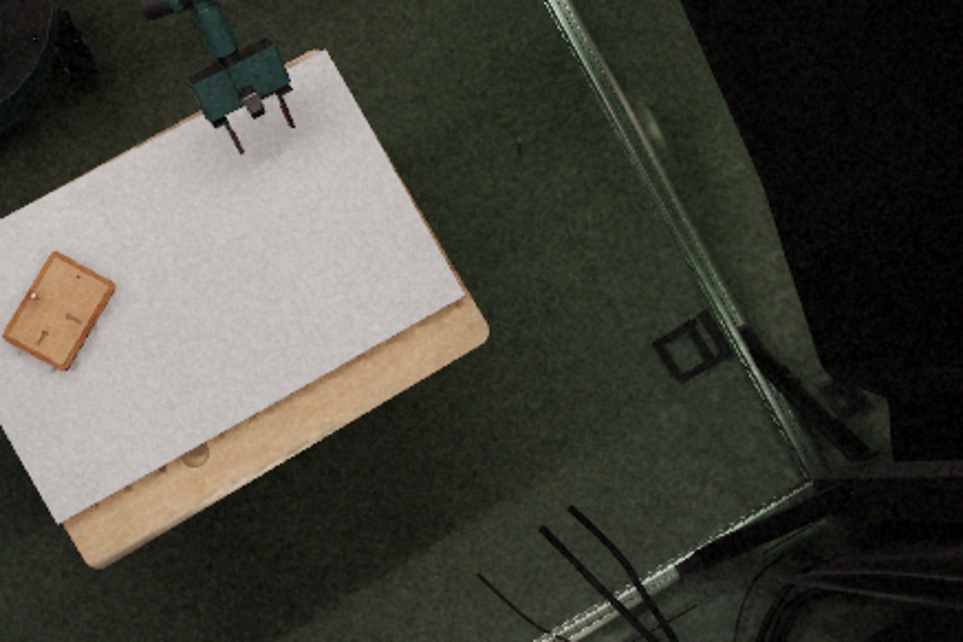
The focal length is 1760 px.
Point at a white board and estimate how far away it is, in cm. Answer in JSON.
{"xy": [272, 294], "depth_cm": 306.9}
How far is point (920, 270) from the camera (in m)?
3.023
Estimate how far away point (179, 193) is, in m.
3.057
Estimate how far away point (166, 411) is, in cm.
302.2
